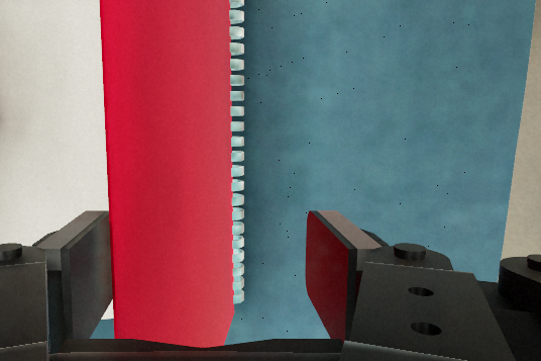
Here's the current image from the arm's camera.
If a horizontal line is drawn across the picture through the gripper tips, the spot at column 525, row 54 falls above it.
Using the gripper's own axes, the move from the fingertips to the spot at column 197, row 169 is 0.7 cm left, 1.2 cm up and 7.2 cm forward.
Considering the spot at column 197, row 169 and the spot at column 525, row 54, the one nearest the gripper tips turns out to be the spot at column 197, row 169.
